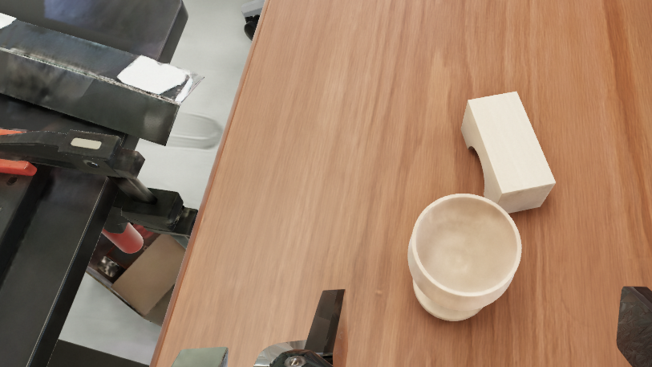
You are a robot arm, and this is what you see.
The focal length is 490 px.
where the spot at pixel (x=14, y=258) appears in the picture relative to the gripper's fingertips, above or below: above
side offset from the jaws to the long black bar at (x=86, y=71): left 247mm
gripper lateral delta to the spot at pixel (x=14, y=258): left 263mm
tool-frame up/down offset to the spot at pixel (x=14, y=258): down 39mm
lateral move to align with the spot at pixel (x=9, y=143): left 264mm
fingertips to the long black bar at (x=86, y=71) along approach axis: 212mm
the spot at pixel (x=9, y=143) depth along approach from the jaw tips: 150mm
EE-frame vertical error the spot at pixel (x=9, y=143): up 31mm
